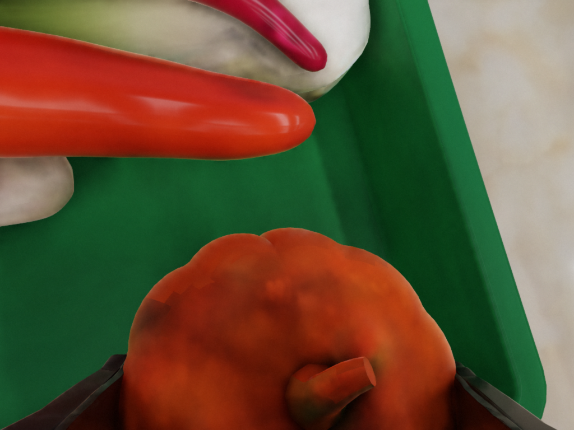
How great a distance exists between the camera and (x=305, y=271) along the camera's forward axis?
0.398ft

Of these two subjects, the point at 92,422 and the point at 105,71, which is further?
the point at 105,71

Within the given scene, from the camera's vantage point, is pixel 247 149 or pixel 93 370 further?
pixel 93 370

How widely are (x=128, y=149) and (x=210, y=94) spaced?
2.7 cm

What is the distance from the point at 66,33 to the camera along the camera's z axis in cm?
18.0

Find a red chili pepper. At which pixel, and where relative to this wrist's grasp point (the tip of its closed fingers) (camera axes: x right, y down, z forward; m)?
[277,33], offset (-0.004, -0.087, 0.043)

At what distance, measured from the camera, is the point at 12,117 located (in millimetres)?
143

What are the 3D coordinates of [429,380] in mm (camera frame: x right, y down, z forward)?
(29, 34, 122)

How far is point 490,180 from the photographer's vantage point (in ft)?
0.88

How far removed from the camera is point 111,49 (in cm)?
15.7

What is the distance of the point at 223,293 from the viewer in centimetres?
11.9

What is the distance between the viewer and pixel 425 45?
7.79 inches

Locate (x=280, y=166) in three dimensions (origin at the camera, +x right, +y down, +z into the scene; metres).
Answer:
(-0.003, -0.020, 0.244)

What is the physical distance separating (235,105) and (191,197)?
0.265 ft

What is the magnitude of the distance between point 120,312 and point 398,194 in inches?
4.51

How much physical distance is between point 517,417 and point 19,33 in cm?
14.2

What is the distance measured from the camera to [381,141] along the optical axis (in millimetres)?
230

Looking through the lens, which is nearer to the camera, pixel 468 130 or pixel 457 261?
pixel 457 261
